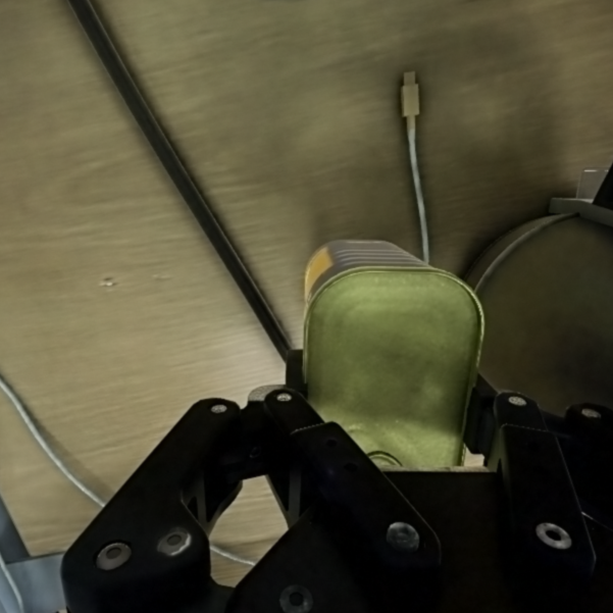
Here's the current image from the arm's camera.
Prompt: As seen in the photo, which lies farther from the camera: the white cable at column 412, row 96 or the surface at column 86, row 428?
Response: Of the white cable at column 412, row 96 and the surface at column 86, row 428, the one farther from the camera is the surface at column 86, row 428.

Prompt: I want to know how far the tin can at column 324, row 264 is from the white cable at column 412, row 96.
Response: Between the tin can at column 324, row 264 and the white cable at column 412, row 96, the distance is 14.3 centimeters.

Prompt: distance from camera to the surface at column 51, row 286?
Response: The distance from the camera to the surface at column 51, row 286 is 27.0 centimeters.

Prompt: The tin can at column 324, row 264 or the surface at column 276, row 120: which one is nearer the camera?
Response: Between the tin can at column 324, row 264 and the surface at column 276, row 120, the one that comes first in depth is the tin can at column 324, row 264.

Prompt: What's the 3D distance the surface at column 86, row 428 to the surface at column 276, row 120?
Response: The real-world distance between the surface at column 86, row 428 and the surface at column 276, row 120 is approximately 25.6 centimeters.

